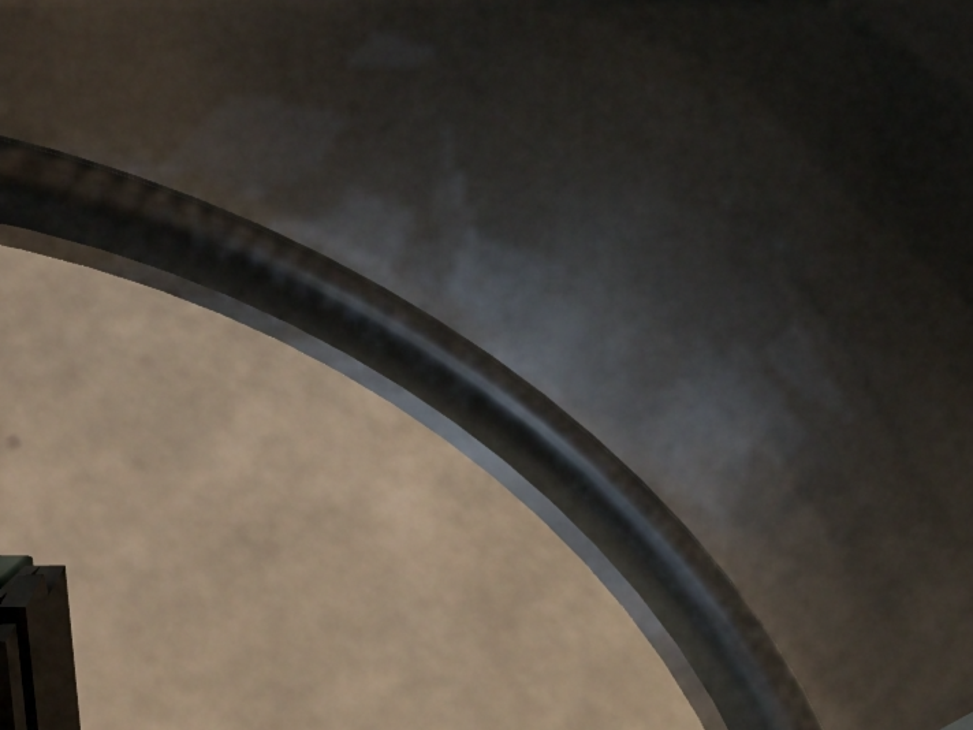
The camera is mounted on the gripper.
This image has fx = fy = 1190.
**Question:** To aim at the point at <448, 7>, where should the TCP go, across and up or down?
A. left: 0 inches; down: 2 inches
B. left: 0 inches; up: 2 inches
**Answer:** B. left: 0 inches; up: 2 inches

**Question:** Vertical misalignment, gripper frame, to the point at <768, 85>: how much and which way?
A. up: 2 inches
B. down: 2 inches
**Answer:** A. up: 2 inches

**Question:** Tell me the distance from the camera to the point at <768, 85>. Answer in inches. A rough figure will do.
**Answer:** 4 inches.

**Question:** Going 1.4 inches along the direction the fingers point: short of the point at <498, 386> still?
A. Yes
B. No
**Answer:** B. No

